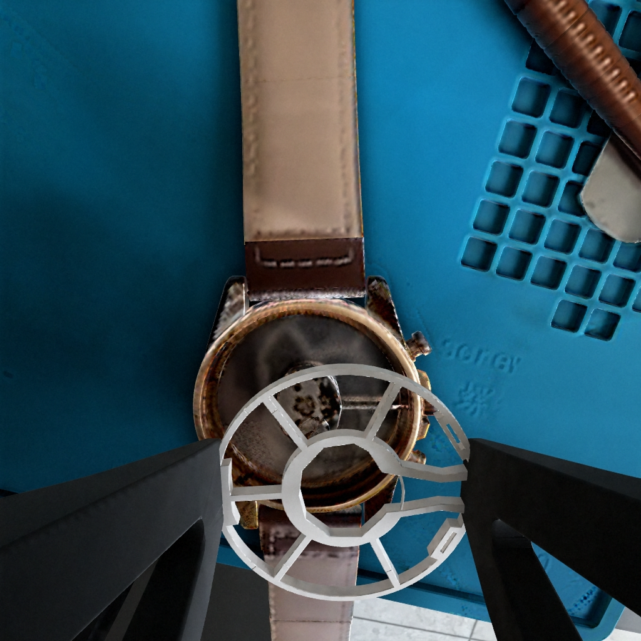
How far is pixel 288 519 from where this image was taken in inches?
4.15

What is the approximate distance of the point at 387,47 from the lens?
0.09 metres

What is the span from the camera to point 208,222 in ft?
0.32

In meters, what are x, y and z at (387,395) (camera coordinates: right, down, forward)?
(0.011, 0.012, 0.076)

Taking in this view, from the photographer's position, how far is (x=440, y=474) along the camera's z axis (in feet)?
0.26

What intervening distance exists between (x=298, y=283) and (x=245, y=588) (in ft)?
2.82

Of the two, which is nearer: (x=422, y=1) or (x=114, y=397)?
(x=422, y=1)

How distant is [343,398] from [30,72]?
92 millimetres

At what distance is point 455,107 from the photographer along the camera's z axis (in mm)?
92

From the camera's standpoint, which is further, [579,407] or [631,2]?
[579,407]

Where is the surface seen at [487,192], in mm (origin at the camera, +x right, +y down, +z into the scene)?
(35, -27, 96)

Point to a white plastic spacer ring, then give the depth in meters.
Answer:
(395, 580), 0.085 meters

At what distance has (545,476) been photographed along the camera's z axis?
0.05 meters

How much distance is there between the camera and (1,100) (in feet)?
0.30

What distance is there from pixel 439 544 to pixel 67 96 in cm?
11.2

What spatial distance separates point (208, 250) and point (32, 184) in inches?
1.52

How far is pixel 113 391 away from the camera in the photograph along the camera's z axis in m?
0.11
